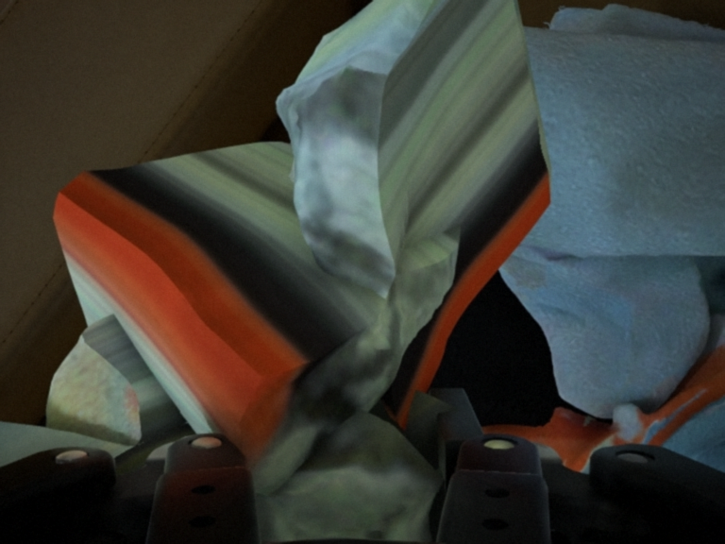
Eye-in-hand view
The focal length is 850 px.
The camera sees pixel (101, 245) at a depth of 16.1 centimetres.
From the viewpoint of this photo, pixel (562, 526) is 12.2 centimetres away.
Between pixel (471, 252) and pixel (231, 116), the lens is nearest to pixel (471, 252).
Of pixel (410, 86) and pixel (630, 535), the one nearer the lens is pixel (630, 535).
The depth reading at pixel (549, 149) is 29.5 centimetres.
